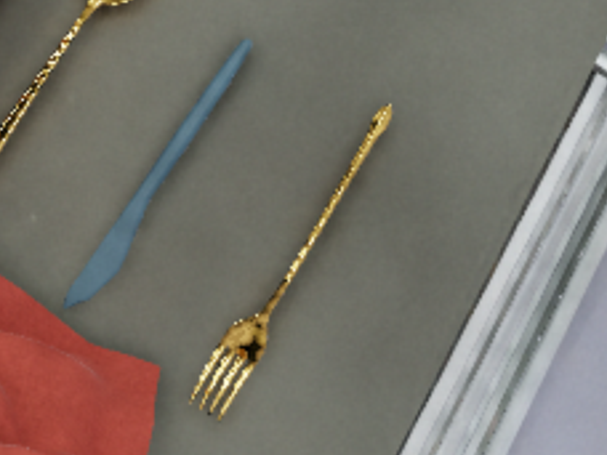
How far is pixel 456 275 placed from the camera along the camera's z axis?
0.858m

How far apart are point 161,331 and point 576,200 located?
284mm

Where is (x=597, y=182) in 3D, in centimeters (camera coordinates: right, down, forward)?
(19.3, -3.0, 95.2)

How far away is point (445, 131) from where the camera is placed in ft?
2.864

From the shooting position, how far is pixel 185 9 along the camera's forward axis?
2.737ft

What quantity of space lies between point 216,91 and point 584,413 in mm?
278

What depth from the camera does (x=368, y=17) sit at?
870 millimetres

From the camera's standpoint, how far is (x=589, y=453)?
801 millimetres

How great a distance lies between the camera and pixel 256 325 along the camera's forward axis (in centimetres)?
80.8

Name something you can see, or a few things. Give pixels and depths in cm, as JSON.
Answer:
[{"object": "gold fork", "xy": [251, 336], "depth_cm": 80.8}]

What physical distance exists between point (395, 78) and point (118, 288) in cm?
21.3

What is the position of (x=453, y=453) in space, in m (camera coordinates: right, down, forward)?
(0.087, 0.131, 0.854)

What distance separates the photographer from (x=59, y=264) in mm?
786

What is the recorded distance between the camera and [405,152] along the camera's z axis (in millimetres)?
862
